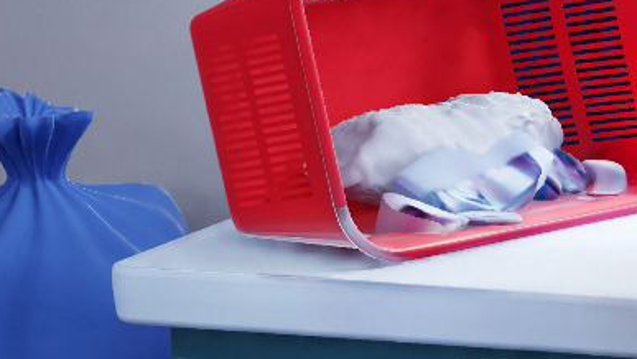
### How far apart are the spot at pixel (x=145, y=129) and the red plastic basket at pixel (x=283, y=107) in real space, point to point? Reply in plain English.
Estimated: 102 centimeters.

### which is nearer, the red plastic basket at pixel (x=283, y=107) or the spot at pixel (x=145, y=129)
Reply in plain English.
The red plastic basket at pixel (x=283, y=107) is closer to the camera.

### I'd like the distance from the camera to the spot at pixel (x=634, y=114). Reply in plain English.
Maybe 470 centimeters.

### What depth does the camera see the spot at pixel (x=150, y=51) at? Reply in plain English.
I'd say 553 centimeters.

